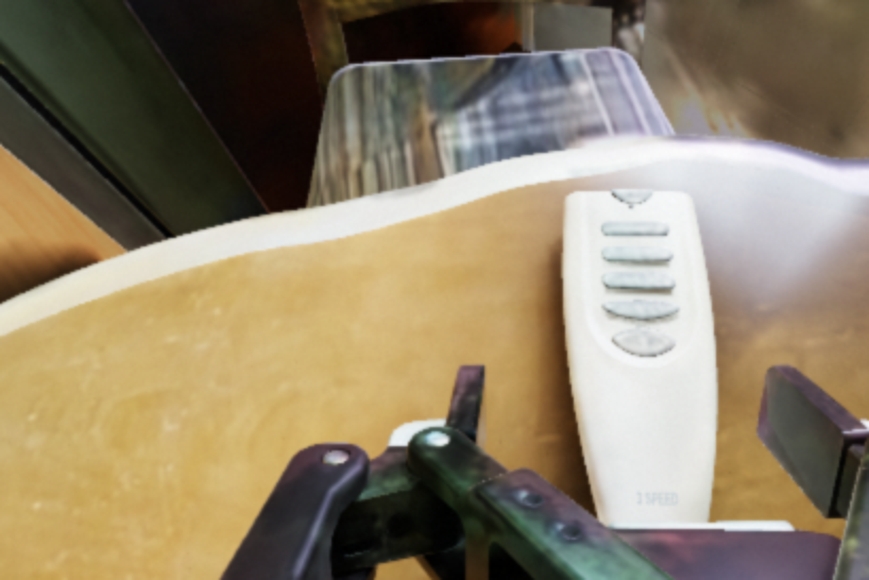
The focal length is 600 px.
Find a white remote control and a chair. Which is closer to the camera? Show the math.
White remote control: at (663, 445), depth ≈ 17.8 cm
Chair: at (547, 107), depth ≈ 66.2 cm
Depths: 17.8 < 66.2
Closer to the camera: white remote control
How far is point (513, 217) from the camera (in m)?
0.24
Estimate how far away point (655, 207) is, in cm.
21.8
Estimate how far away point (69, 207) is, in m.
1.18
